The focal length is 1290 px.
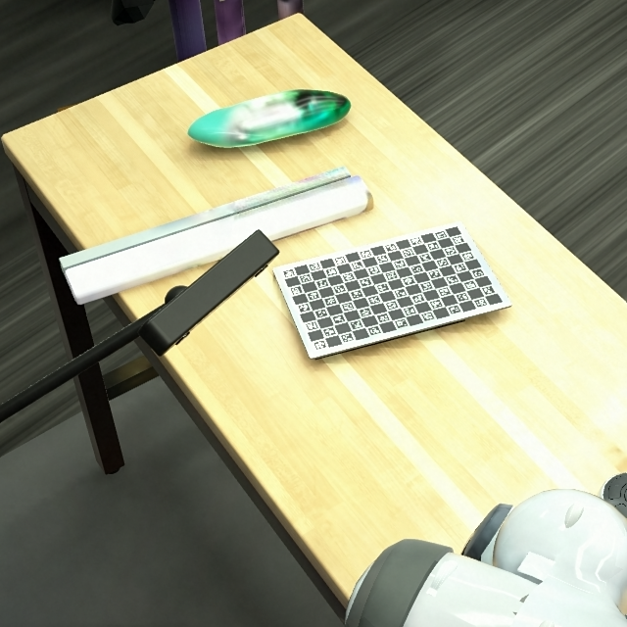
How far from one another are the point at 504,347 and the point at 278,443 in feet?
1.156

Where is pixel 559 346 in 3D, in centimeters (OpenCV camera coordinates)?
(34.6, 4.6, 180.9)

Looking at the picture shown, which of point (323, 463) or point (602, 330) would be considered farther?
point (602, 330)

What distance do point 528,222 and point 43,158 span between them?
798mm

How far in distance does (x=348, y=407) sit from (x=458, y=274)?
27.9cm

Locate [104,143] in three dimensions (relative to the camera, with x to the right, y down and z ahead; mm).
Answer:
(-348, -283, 2145)

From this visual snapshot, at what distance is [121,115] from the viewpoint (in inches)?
86.35

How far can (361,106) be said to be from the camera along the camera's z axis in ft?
7.160

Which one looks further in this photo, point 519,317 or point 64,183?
point 64,183

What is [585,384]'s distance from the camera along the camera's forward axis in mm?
1761

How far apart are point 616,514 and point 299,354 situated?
3.196 ft

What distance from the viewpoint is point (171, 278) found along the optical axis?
75.88 inches

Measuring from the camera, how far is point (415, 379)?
1.779 metres

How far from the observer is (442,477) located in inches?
65.67

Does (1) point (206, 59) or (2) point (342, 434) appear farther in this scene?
(1) point (206, 59)

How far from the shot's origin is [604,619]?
2.633 feet

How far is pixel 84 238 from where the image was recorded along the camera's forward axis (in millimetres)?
1992
